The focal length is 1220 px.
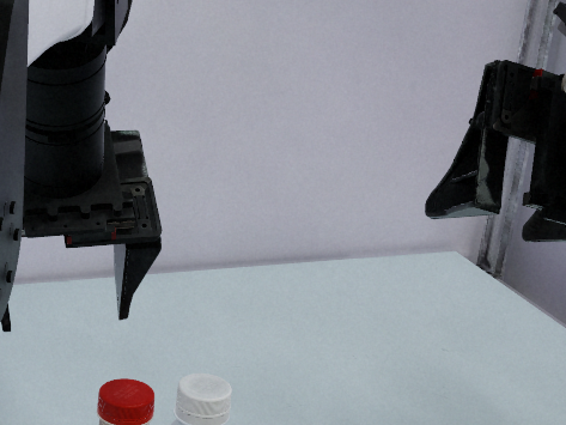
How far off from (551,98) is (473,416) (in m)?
0.447

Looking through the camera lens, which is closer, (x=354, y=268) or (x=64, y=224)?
(x=64, y=224)

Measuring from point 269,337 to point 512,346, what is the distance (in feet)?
0.879

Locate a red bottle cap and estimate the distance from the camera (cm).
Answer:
[133,394], 84.3 cm

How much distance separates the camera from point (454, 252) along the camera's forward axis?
159.0 centimetres

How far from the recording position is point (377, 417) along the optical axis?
1.163 meters

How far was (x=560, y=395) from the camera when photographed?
49.34 inches

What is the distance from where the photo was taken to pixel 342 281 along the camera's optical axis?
145.4cm

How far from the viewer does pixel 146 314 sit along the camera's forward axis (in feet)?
4.281

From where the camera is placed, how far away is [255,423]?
3.680 feet

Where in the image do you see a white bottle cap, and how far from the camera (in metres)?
[198,410], 0.695 metres

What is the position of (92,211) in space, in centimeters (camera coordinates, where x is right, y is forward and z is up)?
(-11.7, 74.2, 0.1)

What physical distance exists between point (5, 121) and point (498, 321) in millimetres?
1054

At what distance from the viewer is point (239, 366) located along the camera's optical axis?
4.004 feet

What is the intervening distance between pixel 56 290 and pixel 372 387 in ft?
1.207

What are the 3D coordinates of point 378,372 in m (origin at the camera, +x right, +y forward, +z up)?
(0.096, 1.248, -0.163)

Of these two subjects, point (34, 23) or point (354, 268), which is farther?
point (354, 268)

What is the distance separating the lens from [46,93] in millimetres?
674

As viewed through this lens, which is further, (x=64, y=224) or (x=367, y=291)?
(x=367, y=291)
